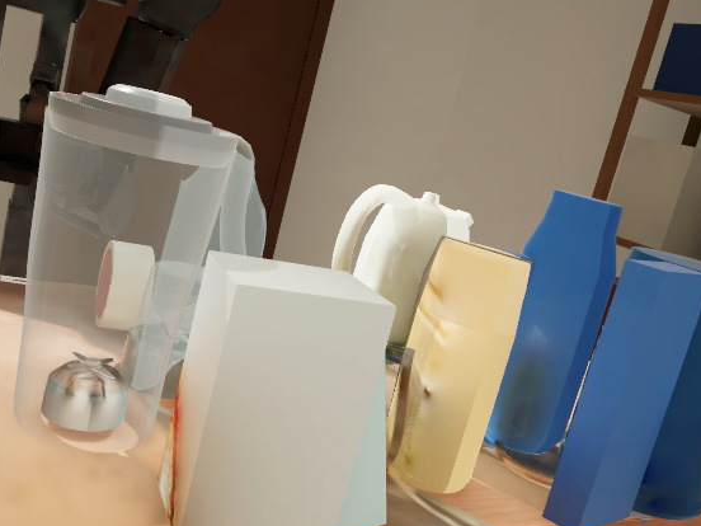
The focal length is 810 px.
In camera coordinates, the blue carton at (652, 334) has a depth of 25.9 inches.
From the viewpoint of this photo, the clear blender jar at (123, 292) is 22.4 inches away.
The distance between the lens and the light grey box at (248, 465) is 20.5 inches.
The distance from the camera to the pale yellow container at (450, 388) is 26.3 inches.
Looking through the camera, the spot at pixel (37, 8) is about 48.0 inches away.
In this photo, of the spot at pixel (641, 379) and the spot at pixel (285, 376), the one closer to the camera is the spot at pixel (285, 376).
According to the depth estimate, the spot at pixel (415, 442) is 26.8 inches from the camera.
